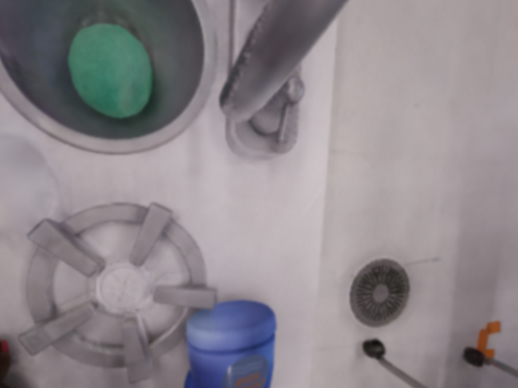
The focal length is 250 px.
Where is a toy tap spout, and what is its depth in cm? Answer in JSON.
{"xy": [315, 7], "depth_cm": 6.3}
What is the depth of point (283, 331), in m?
0.24
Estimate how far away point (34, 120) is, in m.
0.17
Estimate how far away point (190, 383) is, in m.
0.19
